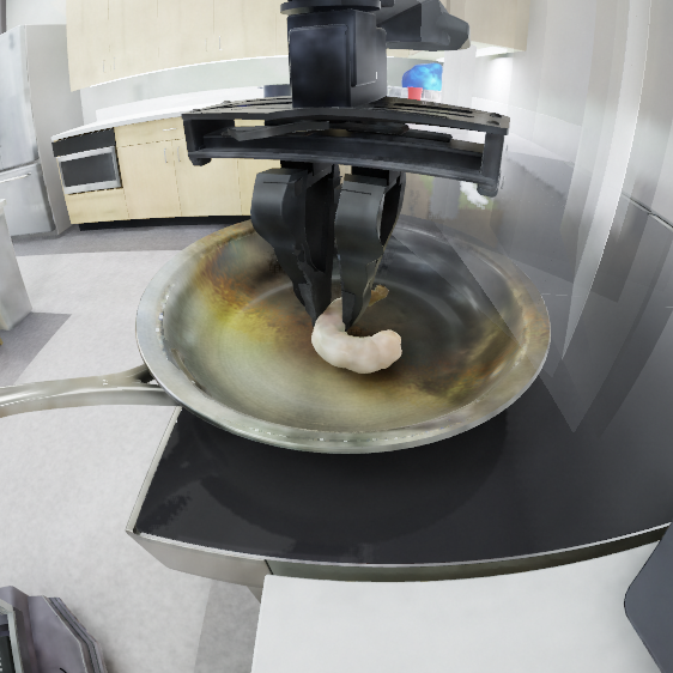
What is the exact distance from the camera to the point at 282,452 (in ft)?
0.532

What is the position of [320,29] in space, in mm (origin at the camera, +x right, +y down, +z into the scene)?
(-7, -114, 113)

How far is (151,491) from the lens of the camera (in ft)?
0.466

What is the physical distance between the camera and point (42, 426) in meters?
1.132

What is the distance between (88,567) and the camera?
0.774 meters

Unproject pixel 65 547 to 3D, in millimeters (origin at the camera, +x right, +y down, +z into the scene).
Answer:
(-773, 605, 802)

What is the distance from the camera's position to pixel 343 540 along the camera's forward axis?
0.130 metres

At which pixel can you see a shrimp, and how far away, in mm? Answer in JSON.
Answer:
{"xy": [332, 335], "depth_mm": 192}

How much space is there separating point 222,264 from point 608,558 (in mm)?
267

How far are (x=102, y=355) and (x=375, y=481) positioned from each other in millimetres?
1664

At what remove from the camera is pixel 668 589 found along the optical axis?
72 millimetres

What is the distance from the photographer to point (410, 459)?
15.9 centimetres

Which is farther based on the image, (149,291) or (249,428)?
(149,291)

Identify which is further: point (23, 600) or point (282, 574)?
point (23, 600)

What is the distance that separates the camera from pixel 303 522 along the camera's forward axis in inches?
5.34

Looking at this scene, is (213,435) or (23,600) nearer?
(213,435)

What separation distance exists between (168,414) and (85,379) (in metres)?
1.224

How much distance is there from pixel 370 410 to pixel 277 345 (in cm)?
6.8
